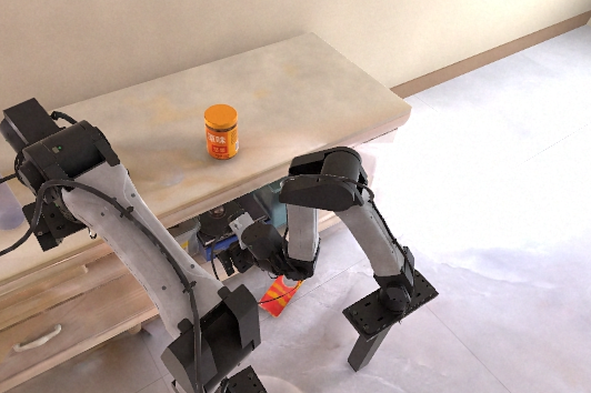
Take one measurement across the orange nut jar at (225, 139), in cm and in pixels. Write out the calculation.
Actual size ≈ 7.2 cm
Edge pixels: (206, 140), (237, 139)
Size in the image = sqrt((237 - 206)^2 + (140 - 139)^2) = 31 px
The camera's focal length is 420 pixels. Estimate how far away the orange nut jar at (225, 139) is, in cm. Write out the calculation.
Depth = focal length * actual size / size in the image = 420 * 7.2 / 31 = 97.5 cm
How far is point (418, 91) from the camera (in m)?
2.059
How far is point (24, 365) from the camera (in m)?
1.046
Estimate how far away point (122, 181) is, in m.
0.414
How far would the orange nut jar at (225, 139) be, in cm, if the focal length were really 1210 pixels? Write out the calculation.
Depth = focal length * actual size / size in the image = 1210 * 7.2 / 31 = 281.0 cm
